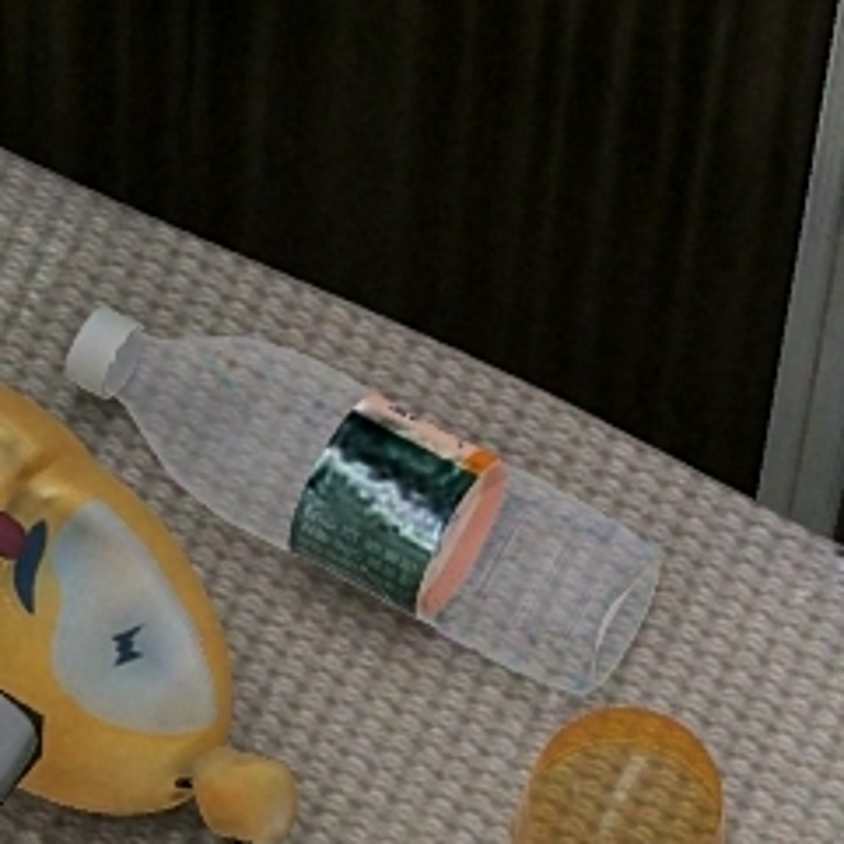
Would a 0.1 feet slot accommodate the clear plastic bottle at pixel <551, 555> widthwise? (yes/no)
no
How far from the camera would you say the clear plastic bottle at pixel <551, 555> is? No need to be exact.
Looks like 8 feet.
